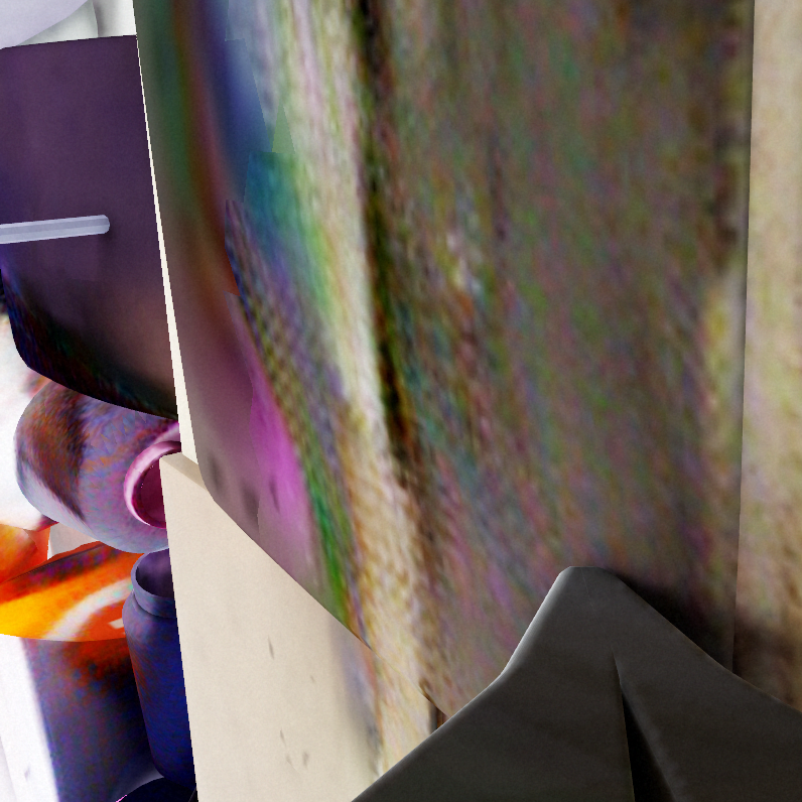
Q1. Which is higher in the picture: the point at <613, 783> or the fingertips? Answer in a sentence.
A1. In the picture, the fingertips appear higher than the point at <613, 783>.

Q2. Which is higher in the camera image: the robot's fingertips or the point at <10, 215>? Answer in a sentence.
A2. The point at <10, 215> is higher in the camera image.

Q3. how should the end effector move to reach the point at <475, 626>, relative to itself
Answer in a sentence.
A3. You'd move 1.1 centimetres left, 1.0 centimetres down and 1.4 centimetres forward.

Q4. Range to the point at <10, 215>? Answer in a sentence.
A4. It's 46.0 centimetres away.

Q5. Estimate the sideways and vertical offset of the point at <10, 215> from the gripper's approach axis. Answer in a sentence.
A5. The in-plane displacement from the gripper axis to the point at <10, 215> amounts to 22.2 centimetres left and 5.4 centimetres down.

